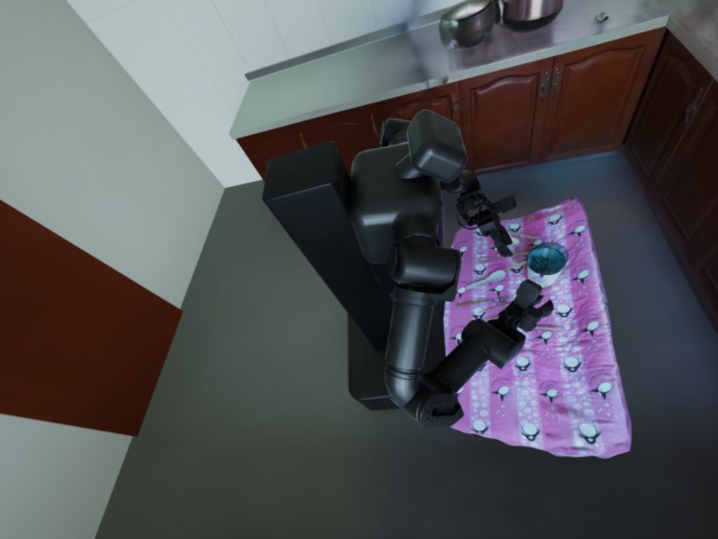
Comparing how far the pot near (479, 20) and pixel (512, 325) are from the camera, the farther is the pot near (479, 20).
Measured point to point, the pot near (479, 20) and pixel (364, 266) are 1471 mm apart.
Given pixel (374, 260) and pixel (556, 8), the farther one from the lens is pixel (556, 8).
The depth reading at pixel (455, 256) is 707 mm.
